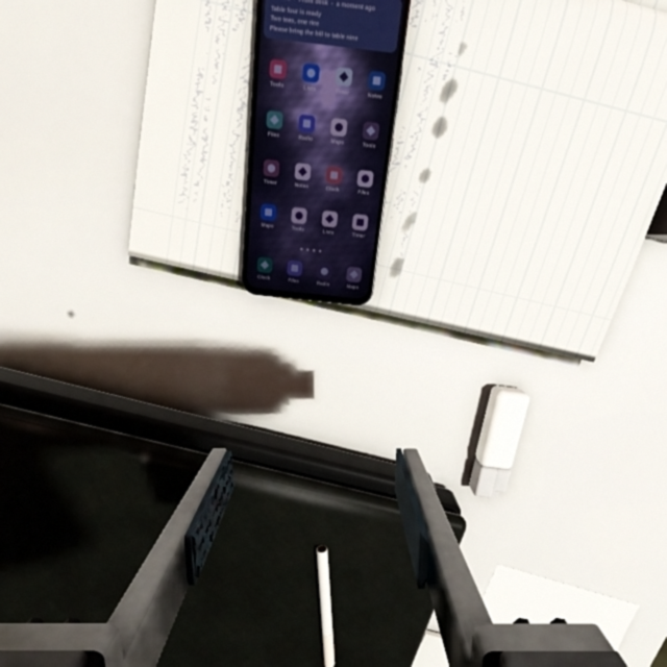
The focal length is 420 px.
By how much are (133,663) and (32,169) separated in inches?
10.39

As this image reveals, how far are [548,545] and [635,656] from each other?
0.129m

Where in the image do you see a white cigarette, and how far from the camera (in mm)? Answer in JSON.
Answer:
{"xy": [324, 562], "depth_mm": 253}

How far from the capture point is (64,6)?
0.747 ft

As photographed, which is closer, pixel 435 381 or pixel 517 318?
pixel 517 318

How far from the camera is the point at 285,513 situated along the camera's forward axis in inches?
9.97

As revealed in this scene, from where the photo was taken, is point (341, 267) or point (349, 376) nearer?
point (341, 267)

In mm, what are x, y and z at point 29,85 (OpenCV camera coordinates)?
(-171, -139, 237)

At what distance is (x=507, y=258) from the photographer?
24.6 cm

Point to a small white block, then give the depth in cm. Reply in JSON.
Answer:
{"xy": [501, 436], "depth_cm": 27.0}

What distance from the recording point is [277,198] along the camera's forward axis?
23.1 centimetres

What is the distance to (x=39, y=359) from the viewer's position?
10.81 inches

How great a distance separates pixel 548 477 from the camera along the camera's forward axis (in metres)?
0.293

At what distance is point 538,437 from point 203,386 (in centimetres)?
22.8

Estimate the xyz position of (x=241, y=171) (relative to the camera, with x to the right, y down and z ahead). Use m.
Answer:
(-0.052, -0.091, 0.235)

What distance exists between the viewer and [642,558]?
0.308 metres

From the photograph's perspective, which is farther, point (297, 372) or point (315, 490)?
point (297, 372)

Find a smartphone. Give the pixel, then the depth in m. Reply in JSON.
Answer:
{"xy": [297, 92], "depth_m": 0.218}

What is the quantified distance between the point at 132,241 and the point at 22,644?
20.6 centimetres

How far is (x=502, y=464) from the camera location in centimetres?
27.5
